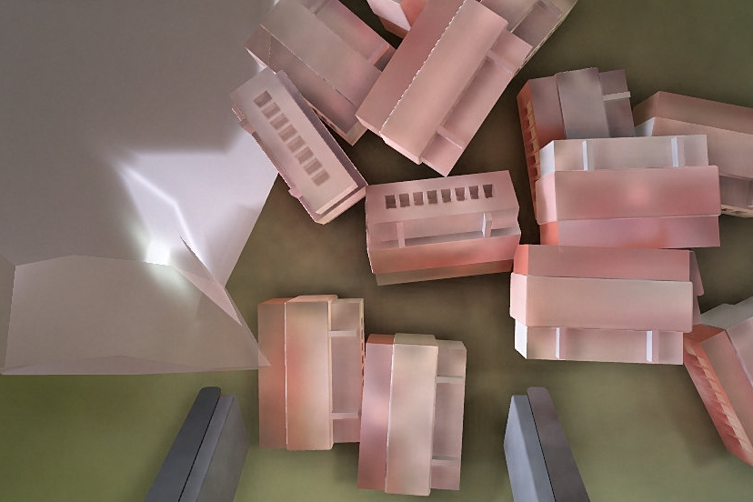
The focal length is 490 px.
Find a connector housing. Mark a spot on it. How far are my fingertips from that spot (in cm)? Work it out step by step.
Where the fingertips would meet: pixel (375, 419), depth ~ 10.5 cm
Connector housing: pixel (426, 381), depth ~ 10.2 cm
Forward = object depth - fingertip depth = 10.2 - 10.5 = -0.3 cm
Right of the fingertips ~ 1.1 cm
Down from the fingertips ~ -0.9 cm
Total distance = sqrt(forward**2 + right**2 + down**2) = sqrt((-0.3)**2 + 1.1**2 + (-0.9)**2) = 1.5 cm
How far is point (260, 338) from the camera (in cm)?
10.3
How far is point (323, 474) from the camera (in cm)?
11.4
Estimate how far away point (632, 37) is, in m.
0.12
